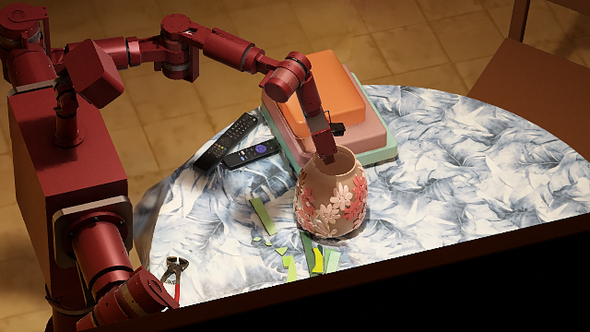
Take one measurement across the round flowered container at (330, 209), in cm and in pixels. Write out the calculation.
Real size ≈ 16.4 cm
Edge pixels: (295, 191), (367, 191)
Size in the image = 367 − 295 = 72 px
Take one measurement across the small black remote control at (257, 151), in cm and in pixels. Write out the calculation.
Real size ≈ 14.9 cm
Edge pixels: (220, 165), (279, 144)
Size in the image = √((279 − 220)² + (165 − 144)²) = 63 px
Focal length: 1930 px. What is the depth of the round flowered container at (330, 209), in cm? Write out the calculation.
Depth = focal length × real size / size in the image = 1930 × 16.4 / 72 = 439.6 cm
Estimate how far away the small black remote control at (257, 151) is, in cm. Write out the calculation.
Depth = focal length × real size / size in the image = 1930 × 14.9 / 63 = 456.5 cm
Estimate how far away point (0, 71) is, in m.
5.78
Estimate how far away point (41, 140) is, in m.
3.76
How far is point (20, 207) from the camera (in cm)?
400.8
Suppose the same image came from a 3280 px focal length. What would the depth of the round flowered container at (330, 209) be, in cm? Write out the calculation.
Depth = focal length × real size / size in the image = 3280 × 16.4 / 72 = 747.1 cm
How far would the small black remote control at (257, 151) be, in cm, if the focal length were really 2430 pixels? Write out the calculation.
Depth = focal length × real size / size in the image = 2430 × 14.9 / 63 = 574.7 cm
